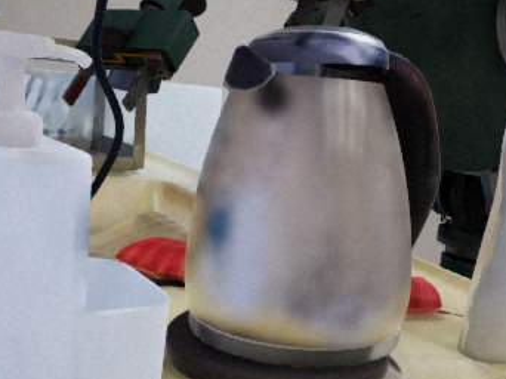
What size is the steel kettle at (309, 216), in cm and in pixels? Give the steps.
Real size ≈ 20.5 cm
Endpoints: (273, 363), (357, 29)
Size in pixels = √((357 − 273)² + (363 − 29)²) = 344 px
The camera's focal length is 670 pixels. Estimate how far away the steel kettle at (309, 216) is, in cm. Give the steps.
Depth = focal length × real size ÷ size in pixels = 670 × 20.5 ÷ 344 = 39.9 cm
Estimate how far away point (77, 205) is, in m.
0.289
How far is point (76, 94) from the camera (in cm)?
87.9
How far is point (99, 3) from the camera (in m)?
0.387
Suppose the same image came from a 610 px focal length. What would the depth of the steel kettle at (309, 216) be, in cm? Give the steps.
Depth = focal length × real size ÷ size in pixels = 610 × 20.5 ÷ 344 = 36.4 cm
